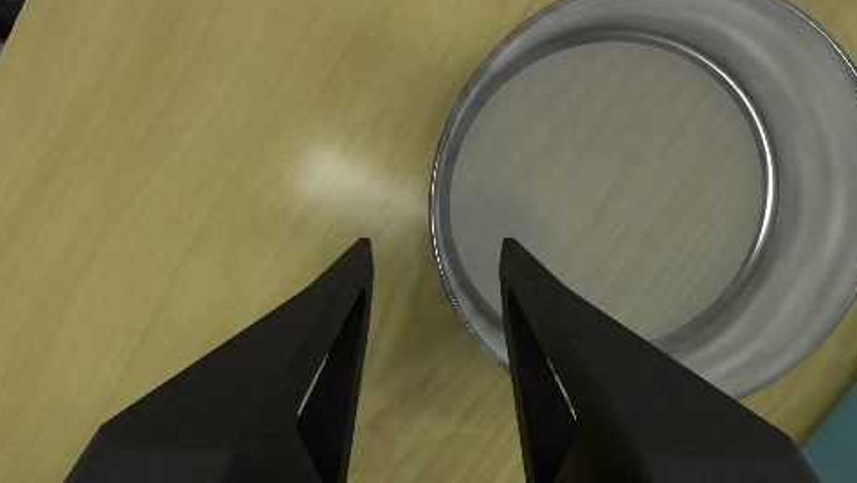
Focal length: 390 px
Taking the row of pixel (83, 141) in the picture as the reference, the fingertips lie below it.
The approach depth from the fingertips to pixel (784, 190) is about 5cm.
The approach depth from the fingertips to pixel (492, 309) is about 2cm.
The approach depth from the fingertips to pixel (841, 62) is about 4cm.
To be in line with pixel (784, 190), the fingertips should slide 14cm to the right.
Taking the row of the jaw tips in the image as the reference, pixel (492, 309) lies below it.
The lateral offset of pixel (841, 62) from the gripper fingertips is 12cm to the right.
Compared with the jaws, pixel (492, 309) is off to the right.
